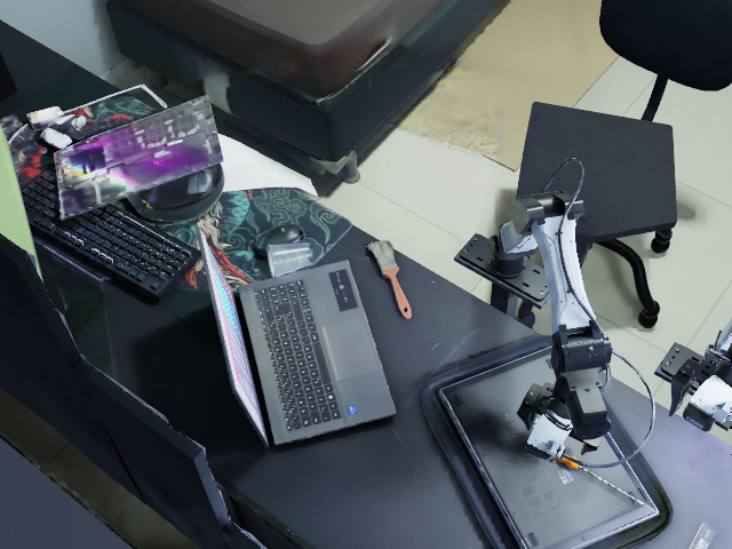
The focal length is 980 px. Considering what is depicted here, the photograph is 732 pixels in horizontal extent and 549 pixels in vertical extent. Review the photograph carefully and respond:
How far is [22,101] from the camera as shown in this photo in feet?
7.796

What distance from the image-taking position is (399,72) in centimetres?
307.2

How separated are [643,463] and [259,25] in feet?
5.507

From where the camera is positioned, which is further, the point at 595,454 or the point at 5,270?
the point at 595,454

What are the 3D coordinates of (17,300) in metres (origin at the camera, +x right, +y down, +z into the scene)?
(-0.477, 0.035, 1.346)

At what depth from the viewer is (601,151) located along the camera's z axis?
2.641 meters

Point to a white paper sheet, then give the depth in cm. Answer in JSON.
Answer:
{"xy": [237, 166], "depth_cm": 221.0}

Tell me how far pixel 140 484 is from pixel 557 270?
805mm

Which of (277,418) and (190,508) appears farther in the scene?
(277,418)

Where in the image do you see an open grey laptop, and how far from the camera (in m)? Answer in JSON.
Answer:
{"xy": [316, 325], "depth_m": 1.918}

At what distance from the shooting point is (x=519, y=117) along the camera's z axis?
3.345m

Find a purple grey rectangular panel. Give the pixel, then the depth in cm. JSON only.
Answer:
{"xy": [124, 169], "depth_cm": 211.8}

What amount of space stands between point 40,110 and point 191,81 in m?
0.955

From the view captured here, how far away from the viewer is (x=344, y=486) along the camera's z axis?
1.742 meters

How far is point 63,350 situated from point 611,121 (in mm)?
1803

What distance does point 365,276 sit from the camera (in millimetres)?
2017

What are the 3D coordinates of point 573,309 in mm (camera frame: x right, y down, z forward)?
(321, 54, 1519)

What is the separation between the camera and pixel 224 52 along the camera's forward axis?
2.977m

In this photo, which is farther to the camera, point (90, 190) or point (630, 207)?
point (630, 207)

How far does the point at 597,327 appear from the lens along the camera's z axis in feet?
4.955
